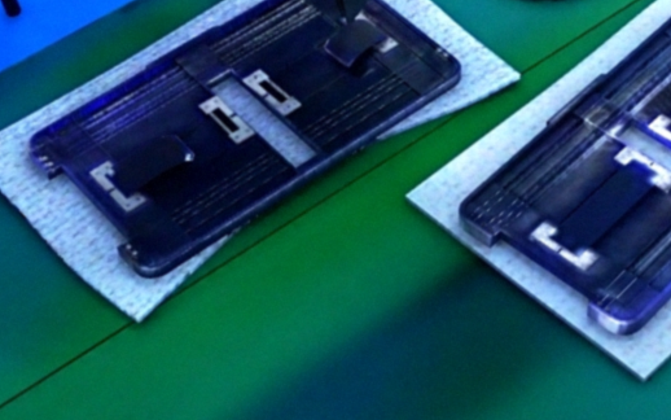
Roughly how far is the spot at pixel x=657, y=184 from the spot at pixel x=101, y=158 in the actual scene (inches)? Number only.
Answer:
15.3
From the camera's point of view, is the spot at pixel x=119, y=367 more than 23 in away? (Y/N)
Answer:
Y
Tell me how far into the scene the spot at pixel x=297, y=402 sits, measured from the camera. I need it in inches. Number only.
Answer:
39.4
how far away is the spot at pixel x=51, y=403 from the camera in this shot
I need it in inches. Number only.
Answer:
39.9
